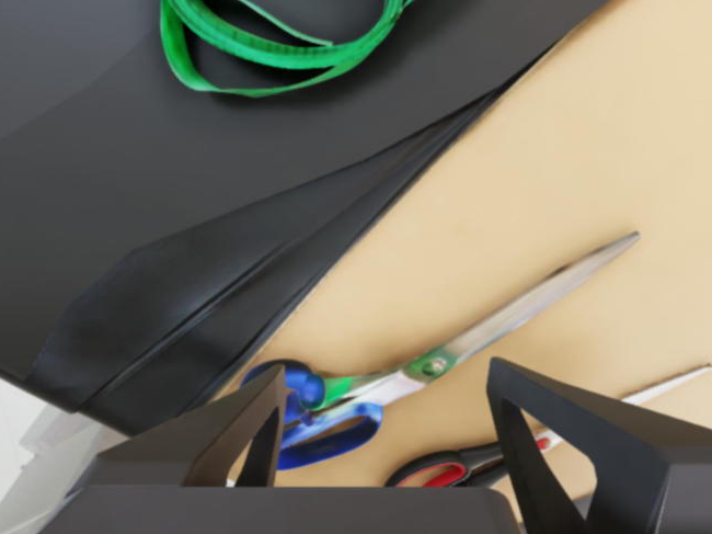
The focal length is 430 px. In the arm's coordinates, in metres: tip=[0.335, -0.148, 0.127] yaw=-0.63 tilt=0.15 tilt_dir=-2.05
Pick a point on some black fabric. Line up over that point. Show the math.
Black fabric: at (418, 141)
Going straight down, the gripper lands at: (371, 255)
Error right in the picture ≈ 0.018 m
Error up in the picture ≈ 0.059 m
Picture right, in the arm's axes = (cos(yaw), sin(yaw)) = (cos(-0.63), sin(-0.63)) = (0.808, -0.589)
Picture up, in the arm's axes = (-sin(yaw), cos(yaw)) = (0.589, 0.808)
Move = error right × picture right + error up × picture up = 0.018 × (0.808, -0.589) + 0.059 × (0.589, 0.808) = (0.049, 0.037) m
Target = tip + move = (0.335, -0.148) + (0.049, 0.037) = (0.384, -0.111) m
Distance to move = √(0.049² + 0.037²) = 0.061 m
Lined up before moving (within 0.02 m)? 0.061 ≥ 0.02, so no
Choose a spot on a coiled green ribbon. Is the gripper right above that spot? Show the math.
Coiled green ribbon: at (225, 37)
Going straight down, the gripper lands at: (371, 255)
Error right in the picture ≈ -0.053 m
Error up in the picture ≈ 0.098 m
Picture right, in the arm's axes = (cos(yaw), sin(yaw)) = (cos(-0.63), sin(-0.63)) = (0.808, -0.589)
Picture up, in the arm's axes = (-sin(yaw), cos(yaw)) = (0.589, 0.808)
Move = error right × picture right + error up × picture up = -0.053 × (0.808, -0.589) + 0.098 × (0.589, 0.808) = (0.015, 0.110) m
Target = tip + move = (0.335, -0.148) + (0.015, 0.110) = (0.350, -0.038) m
Distance to move = √(0.015² + 0.110²) = 0.111 m
Lined up (within 0.02 m)? 0.111 ≥ 0.02, so no
